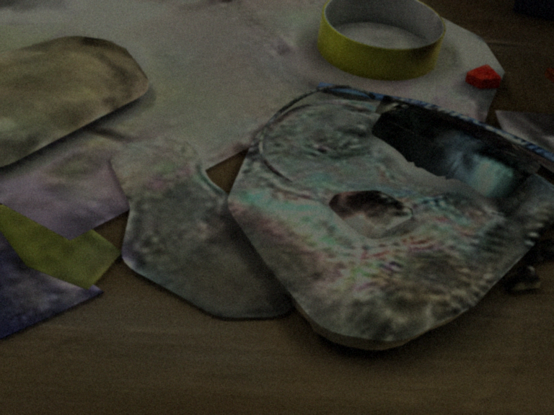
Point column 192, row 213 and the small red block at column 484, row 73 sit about 253 millimetres from each other.
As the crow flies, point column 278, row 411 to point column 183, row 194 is 154 millimetres.
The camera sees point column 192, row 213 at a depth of 583 millimetres.
